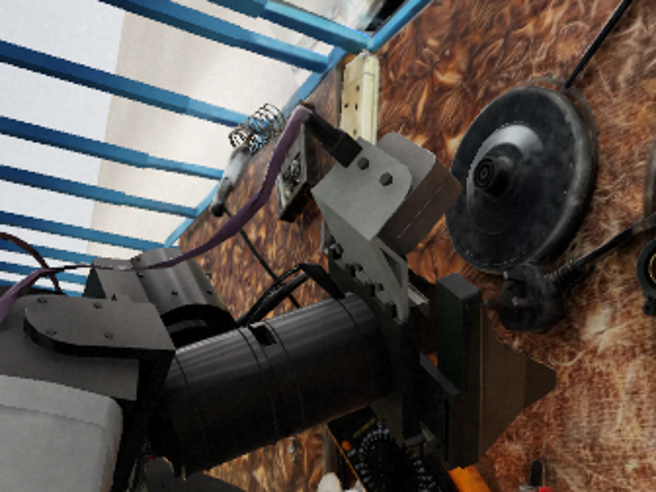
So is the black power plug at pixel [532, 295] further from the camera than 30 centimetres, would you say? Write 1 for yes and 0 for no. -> 1
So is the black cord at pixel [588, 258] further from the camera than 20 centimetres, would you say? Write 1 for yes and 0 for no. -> 1
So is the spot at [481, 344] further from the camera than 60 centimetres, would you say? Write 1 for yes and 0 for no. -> 0
